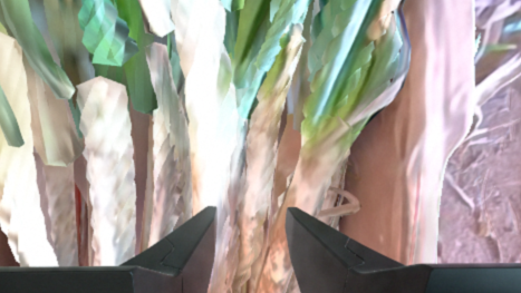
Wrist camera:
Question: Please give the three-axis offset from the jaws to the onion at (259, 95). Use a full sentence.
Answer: The displacement from the fingertips to the onion at (259, 95) in the end-effector frame is 0.7 cm to the right, 4.7 cm up and 4.8 cm forward.

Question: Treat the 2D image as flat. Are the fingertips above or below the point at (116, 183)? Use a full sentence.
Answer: In the 2D image, the fingertips are below the point at (116, 183).

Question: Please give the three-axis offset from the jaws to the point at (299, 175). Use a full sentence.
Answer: The displacement from the fingertips to the point at (299, 175) in the end-effector frame is 2.8 cm to the right, 0.6 cm up and 3.4 cm forward.

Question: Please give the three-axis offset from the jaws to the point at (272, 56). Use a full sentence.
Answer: The displacement from the fingertips to the point at (272, 56) in the end-effector frame is 1.3 cm to the right, 6.6 cm up and 4.1 cm forward.

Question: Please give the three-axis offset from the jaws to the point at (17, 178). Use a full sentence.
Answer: The displacement from the fingertips to the point at (17, 178) in the end-effector frame is 11.5 cm to the left, 0.9 cm up and 3.2 cm forward.

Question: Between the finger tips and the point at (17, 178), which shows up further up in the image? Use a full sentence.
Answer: The point at (17, 178) is further up in the image.

